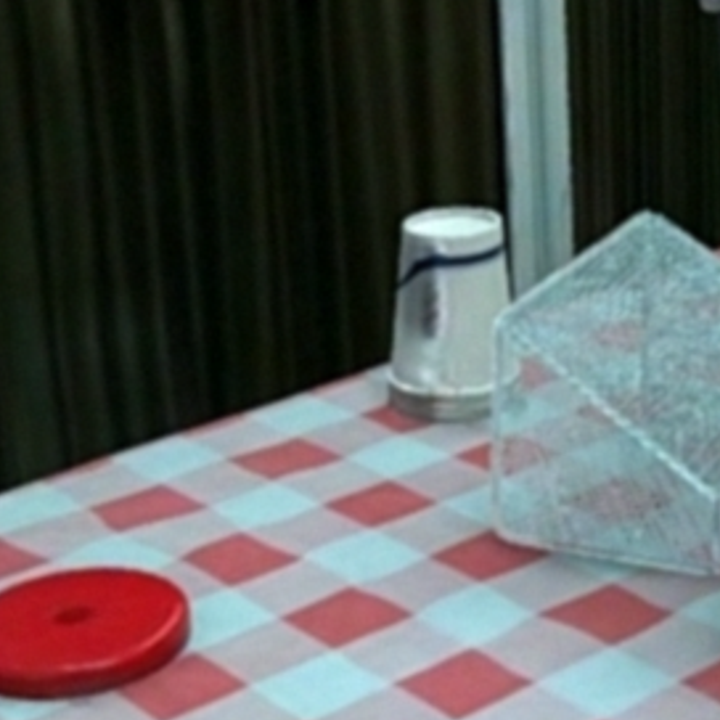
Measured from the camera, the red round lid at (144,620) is 860 millimetres away.
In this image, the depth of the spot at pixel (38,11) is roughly 1164 millimetres.
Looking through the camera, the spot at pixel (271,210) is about 1252 millimetres away.
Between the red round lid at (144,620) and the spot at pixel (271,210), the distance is 443 millimetres.
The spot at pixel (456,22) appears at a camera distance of 1258 millimetres.
